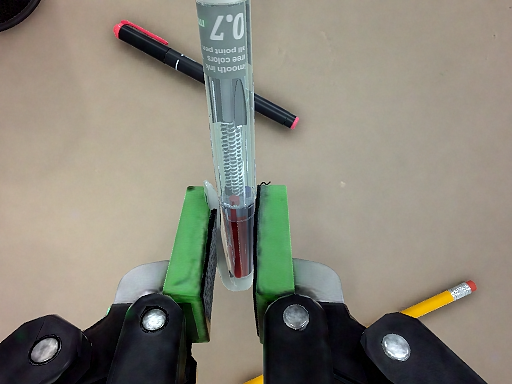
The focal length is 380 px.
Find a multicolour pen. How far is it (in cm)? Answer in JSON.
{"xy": [228, 139], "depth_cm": 8.6}
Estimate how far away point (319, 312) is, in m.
0.074
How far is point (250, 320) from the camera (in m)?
0.238
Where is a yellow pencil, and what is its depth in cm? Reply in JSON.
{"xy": [447, 298], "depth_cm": 23.4}
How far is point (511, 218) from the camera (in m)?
0.245
